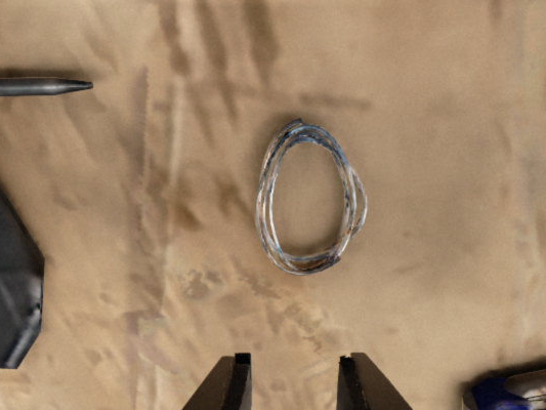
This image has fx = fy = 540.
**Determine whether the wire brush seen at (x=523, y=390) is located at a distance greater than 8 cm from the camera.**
Yes

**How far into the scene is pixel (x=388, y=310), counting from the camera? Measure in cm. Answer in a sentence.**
Measured from the camera, pixel (x=388, y=310) is 16.9 cm away.

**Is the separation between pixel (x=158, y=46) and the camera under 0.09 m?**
No

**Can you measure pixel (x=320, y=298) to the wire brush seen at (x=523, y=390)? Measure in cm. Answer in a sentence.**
The vector from pixel (x=320, y=298) to the wire brush seen at (x=523, y=390) has a length of 7.1 cm.

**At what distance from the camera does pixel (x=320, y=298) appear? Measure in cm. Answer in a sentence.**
The camera is separated from pixel (x=320, y=298) by 16.7 cm.

